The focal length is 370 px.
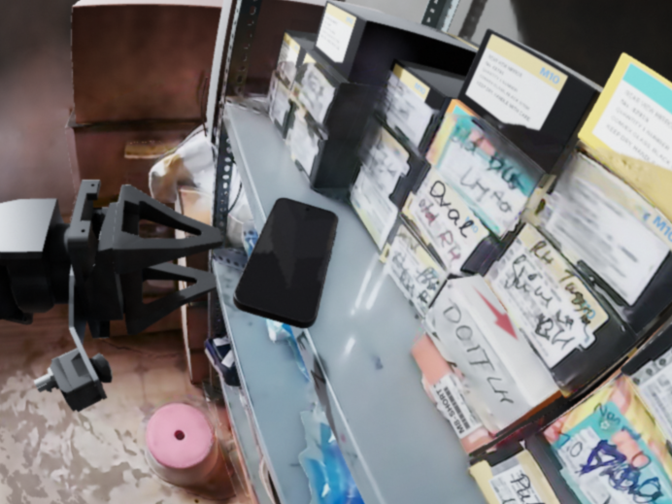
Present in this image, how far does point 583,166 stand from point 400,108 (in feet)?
0.664

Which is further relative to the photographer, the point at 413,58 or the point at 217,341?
the point at 217,341

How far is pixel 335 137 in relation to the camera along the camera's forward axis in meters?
0.405

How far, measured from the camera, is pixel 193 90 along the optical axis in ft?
3.047

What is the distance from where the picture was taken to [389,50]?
34.7cm

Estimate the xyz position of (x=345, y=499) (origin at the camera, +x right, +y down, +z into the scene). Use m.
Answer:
(0.010, 0.353, 0.452)

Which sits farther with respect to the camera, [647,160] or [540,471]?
[540,471]

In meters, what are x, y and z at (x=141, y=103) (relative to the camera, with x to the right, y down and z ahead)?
(-0.547, -0.407, 0.888)

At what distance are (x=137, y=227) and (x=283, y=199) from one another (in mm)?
207

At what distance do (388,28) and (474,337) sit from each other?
0.984ft

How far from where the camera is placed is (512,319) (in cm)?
24.6

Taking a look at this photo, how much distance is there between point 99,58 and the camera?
0.742 meters

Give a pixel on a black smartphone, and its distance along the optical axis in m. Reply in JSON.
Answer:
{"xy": [285, 262], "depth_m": 0.342}

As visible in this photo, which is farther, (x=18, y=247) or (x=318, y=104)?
(x=318, y=104)

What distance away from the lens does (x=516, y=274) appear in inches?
9.53

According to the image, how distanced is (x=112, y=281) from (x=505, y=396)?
0.264m

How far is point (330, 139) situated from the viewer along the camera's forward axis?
1.329ft

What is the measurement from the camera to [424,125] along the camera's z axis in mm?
318
